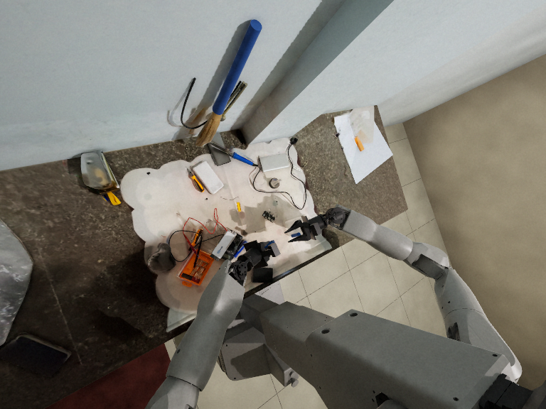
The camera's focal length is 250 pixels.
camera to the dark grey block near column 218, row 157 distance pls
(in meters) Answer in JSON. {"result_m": 1.09}
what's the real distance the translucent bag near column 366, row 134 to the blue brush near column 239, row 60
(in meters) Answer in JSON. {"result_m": 1.15}
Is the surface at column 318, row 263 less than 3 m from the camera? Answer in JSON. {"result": true}
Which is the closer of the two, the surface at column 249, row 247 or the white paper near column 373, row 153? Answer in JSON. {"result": "surface at column 249, row 247"}
